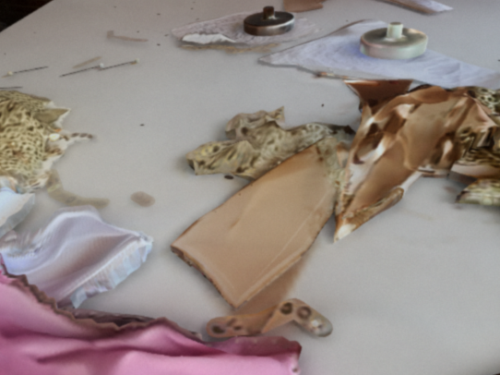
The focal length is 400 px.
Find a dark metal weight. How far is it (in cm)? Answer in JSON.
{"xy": [267, 26], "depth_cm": 51.5}
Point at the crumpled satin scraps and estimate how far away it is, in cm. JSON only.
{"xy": [429, 150], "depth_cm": 27.5}
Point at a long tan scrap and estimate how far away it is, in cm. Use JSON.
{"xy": [228, 255], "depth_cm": 22.3}
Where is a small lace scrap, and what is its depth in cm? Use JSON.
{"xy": [247, 162], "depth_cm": 29.3}
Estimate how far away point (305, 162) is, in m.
0.29
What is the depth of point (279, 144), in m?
0.31
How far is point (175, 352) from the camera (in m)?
0.16
